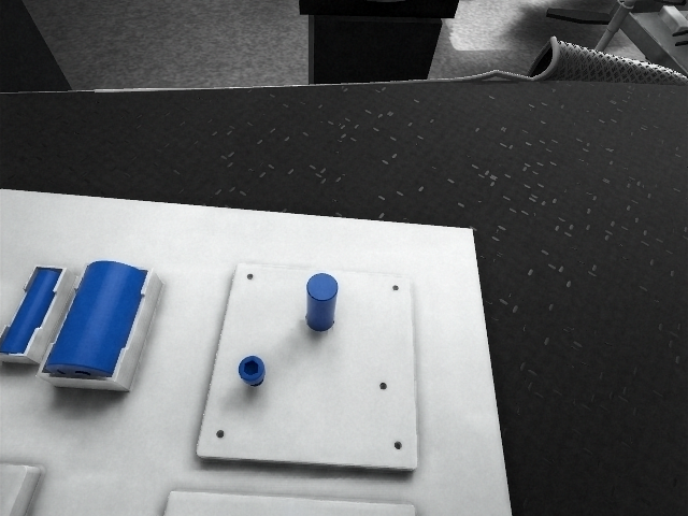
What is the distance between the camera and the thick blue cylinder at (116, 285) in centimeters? In camera coordinates, the thick blue cylinder at (116, 285) has a depth of 22.0 centimeters.
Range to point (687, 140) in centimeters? The scene depth at point (687, 140) is 37.4 centimeters.
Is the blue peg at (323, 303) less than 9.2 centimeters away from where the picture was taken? no
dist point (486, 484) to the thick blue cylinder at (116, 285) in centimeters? A straight line from point (486, 484) to the thick blue cylinder at (116, 285) would be 22.0 centimeters long.
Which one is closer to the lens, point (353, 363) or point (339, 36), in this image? Comparing point (353, 363) with point (339, 36), the nearer to the camera is point (353, 363).
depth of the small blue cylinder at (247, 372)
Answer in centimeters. The distance from the camera to the small blue cylinder at (247, 372) is 21.0 centimeters.
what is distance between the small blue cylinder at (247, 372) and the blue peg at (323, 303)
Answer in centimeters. Going straight from the small blue cylinder at (247, 372) to the blue peg at (323, 303) covers 5.2 centimeters.
